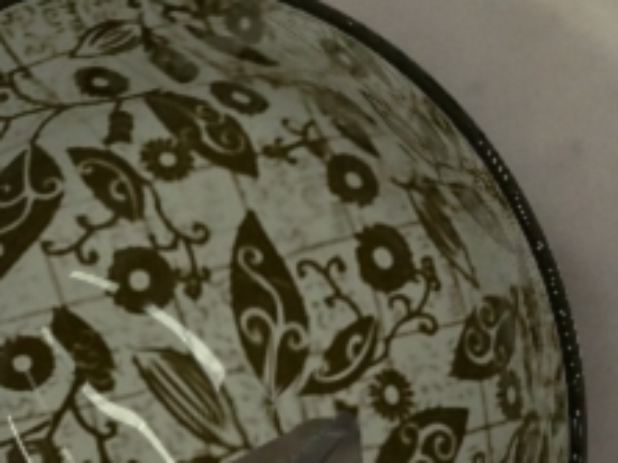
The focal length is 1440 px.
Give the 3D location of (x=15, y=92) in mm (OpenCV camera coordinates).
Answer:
(-42, -20, 215)

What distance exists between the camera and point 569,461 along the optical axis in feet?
0.553

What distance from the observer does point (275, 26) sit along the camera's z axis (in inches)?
7.61

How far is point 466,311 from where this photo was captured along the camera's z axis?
0.701 ft

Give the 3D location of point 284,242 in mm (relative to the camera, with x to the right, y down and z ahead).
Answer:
(-4, 2, 231)

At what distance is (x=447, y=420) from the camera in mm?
219

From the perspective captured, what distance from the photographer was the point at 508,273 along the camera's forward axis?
0.198 m

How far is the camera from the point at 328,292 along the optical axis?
0.752ft

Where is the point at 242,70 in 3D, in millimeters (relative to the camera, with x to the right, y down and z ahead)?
(-9, -23, 211)

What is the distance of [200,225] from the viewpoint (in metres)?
0.235

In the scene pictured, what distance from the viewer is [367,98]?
20.1 cm

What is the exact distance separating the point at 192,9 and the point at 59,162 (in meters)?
0.043

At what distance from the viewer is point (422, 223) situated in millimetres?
215
